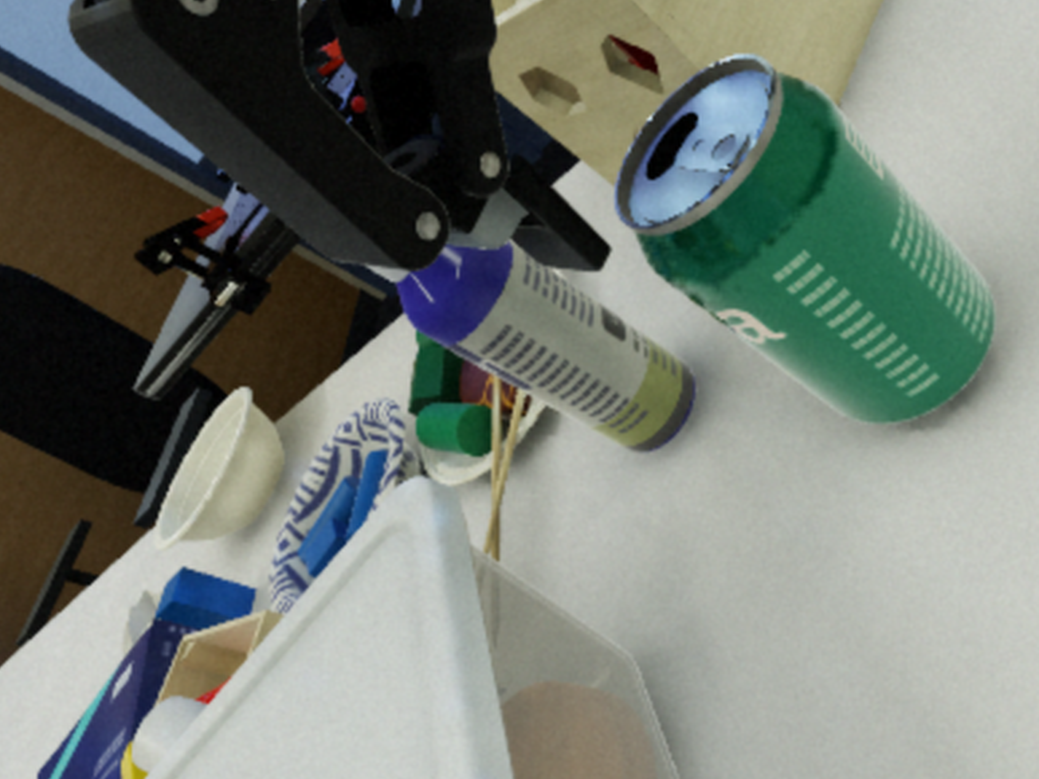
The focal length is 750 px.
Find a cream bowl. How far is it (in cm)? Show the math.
Location: (224, 503)
Edge pixels: (194, 542), (260, 411)
Apparent span = sqrt((260 - 194)^2 + (542 - 411)^2) = 147 px
Actual span: about 12.4 cm
Distance = focal length * actual span / apparent span = 750 * 12.4 / 147 = 63.3 cm
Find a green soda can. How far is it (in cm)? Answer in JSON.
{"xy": [771, 149], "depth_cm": 18.0}
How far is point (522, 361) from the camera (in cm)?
28.8
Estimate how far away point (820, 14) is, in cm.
34.9
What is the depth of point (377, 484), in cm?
47.2
